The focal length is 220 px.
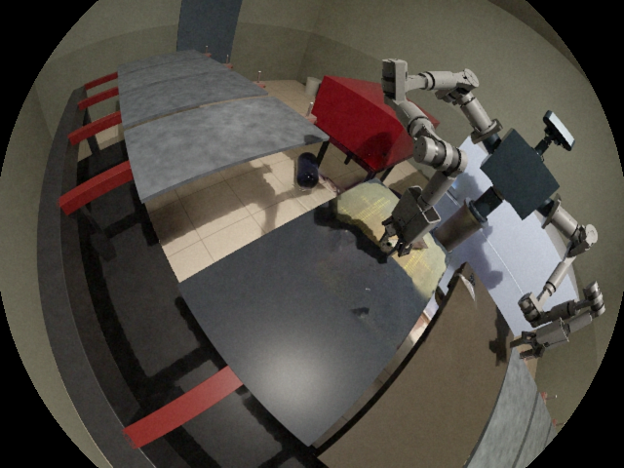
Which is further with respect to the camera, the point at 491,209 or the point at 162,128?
the point at 491,209

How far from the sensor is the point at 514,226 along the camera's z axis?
83.4 cm

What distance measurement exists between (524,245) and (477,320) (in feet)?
2.352

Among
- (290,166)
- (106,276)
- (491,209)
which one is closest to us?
(491,209)

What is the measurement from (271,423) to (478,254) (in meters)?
1.491

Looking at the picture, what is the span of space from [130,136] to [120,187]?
94.5 cm

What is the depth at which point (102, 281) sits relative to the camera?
0.825 m

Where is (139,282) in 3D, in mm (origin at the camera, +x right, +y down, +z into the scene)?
(-951, 267, 924)

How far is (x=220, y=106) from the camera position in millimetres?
815

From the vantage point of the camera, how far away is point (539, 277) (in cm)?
75.9

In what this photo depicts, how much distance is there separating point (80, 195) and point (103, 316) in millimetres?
757

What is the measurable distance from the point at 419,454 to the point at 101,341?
849 mm

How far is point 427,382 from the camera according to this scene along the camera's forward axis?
39.5 cm

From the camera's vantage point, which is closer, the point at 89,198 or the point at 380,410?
the point at 380,410

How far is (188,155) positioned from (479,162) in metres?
1.321

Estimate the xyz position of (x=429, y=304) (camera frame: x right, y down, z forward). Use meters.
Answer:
(0.949, 0.571, 1.526)

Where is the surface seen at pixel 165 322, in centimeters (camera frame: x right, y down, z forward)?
(-74.9, 45.0, 87.6)

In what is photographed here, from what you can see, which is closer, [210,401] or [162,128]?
[210,401]

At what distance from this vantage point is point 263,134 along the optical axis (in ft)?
2.531

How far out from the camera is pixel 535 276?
2.561ft

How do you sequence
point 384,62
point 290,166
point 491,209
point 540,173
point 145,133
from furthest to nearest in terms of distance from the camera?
point 290,166 > point 491,209 > point 145,133 > point 540,173 > point 384,62

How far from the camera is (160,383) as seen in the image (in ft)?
2.286

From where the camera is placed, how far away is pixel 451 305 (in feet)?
1.800
